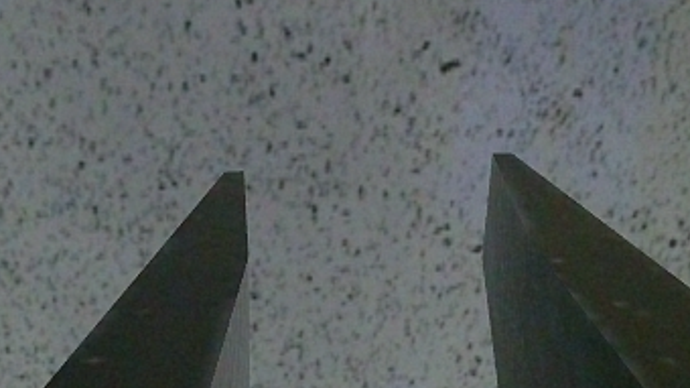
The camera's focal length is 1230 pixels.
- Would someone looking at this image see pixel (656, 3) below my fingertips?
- No.
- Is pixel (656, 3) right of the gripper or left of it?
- Right.
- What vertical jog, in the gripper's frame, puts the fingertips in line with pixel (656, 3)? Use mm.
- 54 mm down.
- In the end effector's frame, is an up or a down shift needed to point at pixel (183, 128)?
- Down.
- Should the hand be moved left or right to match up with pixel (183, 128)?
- Left.
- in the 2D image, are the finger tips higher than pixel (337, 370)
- Yes.
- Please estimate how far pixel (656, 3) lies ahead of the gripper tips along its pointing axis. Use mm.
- 152 mm.
